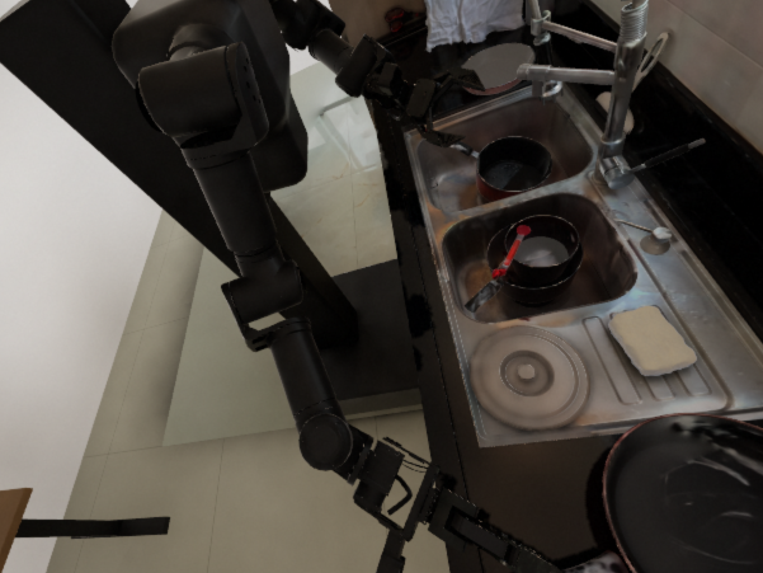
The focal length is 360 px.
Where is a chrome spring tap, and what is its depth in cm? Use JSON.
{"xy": [601, 75], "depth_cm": 62.8}
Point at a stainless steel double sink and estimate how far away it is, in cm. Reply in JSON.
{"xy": [744, 362], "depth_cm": 54.4}
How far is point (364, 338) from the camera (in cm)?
145.2
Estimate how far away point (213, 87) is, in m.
0.430
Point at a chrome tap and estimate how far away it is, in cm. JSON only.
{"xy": [612, 139], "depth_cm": 69.6}
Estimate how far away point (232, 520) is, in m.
1.612
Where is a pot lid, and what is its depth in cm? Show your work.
Pixel: (521, 371)
Opposite edges: (530, 326), (530, 430)
Apparent size = 430 - 326 = 104 px
Real size: about 18.6 cm
Distance = focal length * real size / apparent size = 360 * 18.6 / 104 = 64.4 cm
